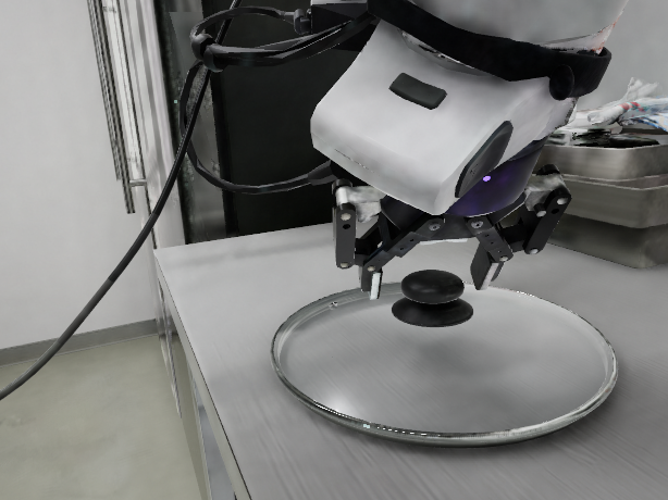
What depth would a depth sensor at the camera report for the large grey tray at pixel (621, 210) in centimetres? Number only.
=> 51.9
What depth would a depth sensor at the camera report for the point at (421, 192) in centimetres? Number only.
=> 18.1
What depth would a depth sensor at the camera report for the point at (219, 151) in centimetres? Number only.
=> 79.0
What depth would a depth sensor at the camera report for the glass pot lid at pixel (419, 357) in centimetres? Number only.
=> 32.1
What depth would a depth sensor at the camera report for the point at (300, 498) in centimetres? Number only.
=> 24.5
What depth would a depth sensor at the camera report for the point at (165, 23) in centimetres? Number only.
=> 71.6
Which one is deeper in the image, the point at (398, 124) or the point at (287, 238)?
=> point at (287, 238)
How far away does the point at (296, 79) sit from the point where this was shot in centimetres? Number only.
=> 81.0
